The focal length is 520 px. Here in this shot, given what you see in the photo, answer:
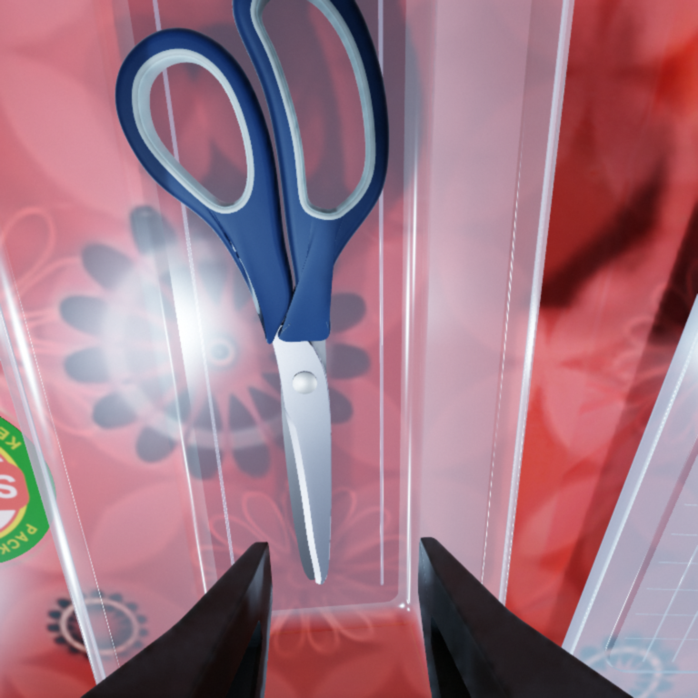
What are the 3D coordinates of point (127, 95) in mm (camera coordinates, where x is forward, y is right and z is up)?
(140, -59, 68)

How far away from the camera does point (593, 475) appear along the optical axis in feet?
0.701

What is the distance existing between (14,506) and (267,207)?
15.3 centimetres

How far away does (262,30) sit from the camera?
13.7 centimetres

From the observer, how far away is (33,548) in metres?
0.208

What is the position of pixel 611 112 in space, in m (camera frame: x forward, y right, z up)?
(0.163, 0.081, 0.073)

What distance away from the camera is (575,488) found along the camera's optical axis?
0.707 ft

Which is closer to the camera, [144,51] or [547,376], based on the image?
[144,51]

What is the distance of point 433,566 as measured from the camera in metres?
0.090

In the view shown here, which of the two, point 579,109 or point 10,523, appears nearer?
point 579,109

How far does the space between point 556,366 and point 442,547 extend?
0.116m

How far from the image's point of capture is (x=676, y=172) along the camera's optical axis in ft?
0.560

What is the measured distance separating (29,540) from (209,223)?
0.150 metres

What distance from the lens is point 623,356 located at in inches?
7.66

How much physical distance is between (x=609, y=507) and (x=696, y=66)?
164mm

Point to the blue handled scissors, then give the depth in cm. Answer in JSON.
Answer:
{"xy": [270, 271], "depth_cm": 16.1}

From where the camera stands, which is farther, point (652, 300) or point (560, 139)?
point (652, 300)

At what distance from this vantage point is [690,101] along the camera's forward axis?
0.163m
